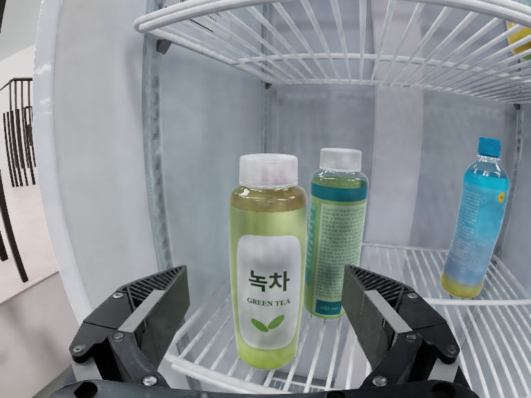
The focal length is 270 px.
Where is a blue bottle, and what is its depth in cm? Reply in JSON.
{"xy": [483, 191], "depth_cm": 23.6}
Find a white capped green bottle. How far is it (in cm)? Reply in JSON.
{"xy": [265, 222], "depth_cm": 16.5}
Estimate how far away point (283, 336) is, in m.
0.191
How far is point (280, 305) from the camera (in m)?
0.181
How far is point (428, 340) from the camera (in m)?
0.069
